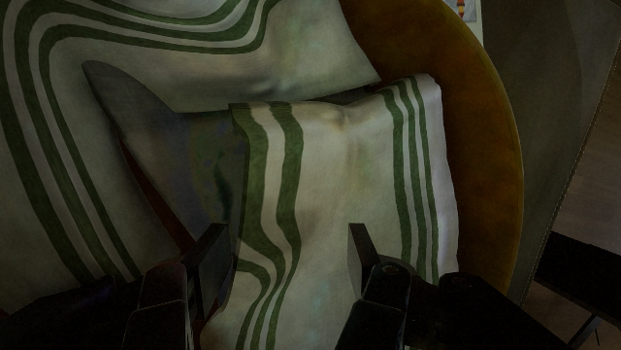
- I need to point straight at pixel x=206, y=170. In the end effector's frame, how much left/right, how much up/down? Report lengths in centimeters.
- 4.3 centimeters left, 3.0 centimeters up
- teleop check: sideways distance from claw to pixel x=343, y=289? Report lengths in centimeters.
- 3.1 centimeters right
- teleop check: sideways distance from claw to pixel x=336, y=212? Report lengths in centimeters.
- 2.4 centimeters right
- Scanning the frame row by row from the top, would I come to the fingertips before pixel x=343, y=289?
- yes
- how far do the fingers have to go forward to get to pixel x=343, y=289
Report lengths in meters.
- 0.038 meters
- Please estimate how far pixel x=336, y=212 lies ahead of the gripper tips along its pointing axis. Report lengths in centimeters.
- 2.4 centimeters
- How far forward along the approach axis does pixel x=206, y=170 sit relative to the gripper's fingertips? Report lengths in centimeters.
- 1.6 centimeters
